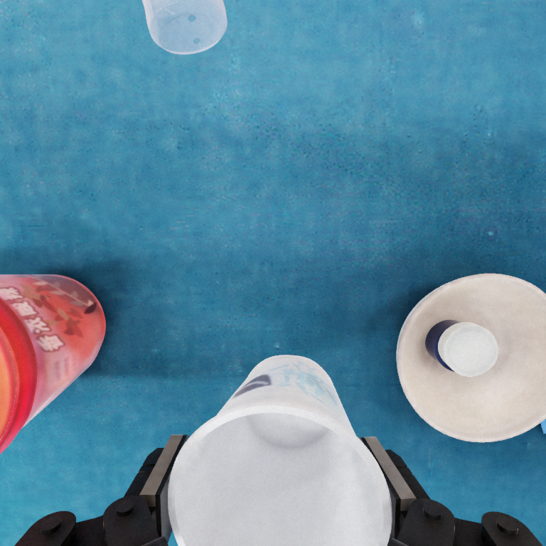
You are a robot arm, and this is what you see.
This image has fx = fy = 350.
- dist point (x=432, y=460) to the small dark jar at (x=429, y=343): 4.4 inches.
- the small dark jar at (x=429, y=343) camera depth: 10.7 inches.
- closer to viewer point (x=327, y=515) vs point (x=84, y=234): Point (x=327, y=515).
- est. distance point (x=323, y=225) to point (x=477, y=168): 5.1 inches.
